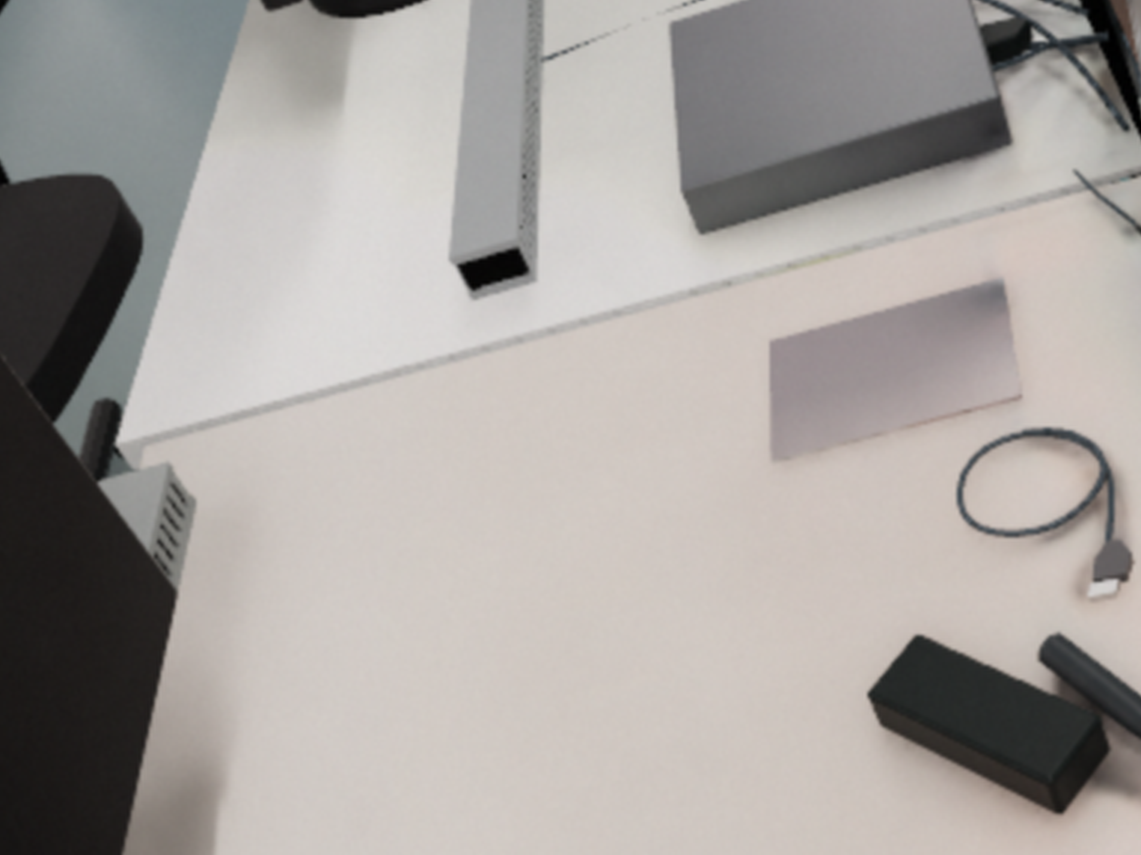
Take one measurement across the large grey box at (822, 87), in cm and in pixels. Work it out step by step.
Real span ≈ 21.7 cm
Edges: (677, 131), (983, 39)
Apparent span = sqrt((983 - 677)^2 + (131 - 39)^2) = 320 px
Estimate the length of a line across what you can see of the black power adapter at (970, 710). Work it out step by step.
Real span ≈ 11.5 cm
Edges: (885, 668), (1092, 772)
Apparent span = sqrt((1092 - 885)^2 + (772 - 668)^2) = 232 px
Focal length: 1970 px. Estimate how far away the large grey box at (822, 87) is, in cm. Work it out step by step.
Depth = focal length * real span / apparent span = 1970 * 21.7 / 320 = 133.6 cm
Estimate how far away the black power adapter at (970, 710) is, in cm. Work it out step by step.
Depth = focal length * real span / apparent span = 1970 * 11.5 / 232 = 97.7 cm
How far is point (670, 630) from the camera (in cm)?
107.7
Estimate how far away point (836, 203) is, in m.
1.316
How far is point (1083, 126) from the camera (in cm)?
129.6
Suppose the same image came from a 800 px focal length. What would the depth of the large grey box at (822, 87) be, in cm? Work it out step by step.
Depth = focal length * real span / apparent span = 800 * 21.7 / 320 = 54.2 cm
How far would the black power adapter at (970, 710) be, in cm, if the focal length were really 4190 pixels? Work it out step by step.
Depth = focal length * real span / apparent span = 4190 * 11.5 / 232 = 207.7 cm
